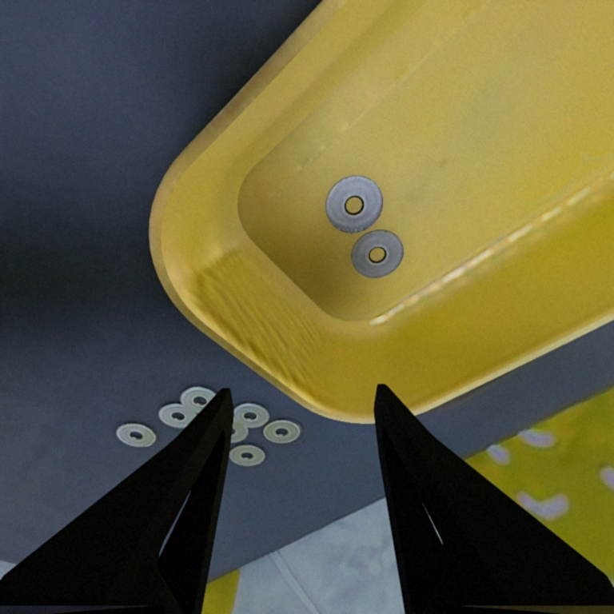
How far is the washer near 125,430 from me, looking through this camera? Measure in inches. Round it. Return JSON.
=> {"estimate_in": 11}
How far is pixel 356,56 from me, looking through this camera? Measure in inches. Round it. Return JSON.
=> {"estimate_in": 6}
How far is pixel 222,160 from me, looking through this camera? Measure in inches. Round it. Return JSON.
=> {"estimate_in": 6}
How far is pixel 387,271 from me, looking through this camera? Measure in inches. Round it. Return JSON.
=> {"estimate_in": 8}
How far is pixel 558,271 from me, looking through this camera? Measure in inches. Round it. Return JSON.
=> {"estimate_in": 7}
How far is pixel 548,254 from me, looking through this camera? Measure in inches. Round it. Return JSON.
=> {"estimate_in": 7}
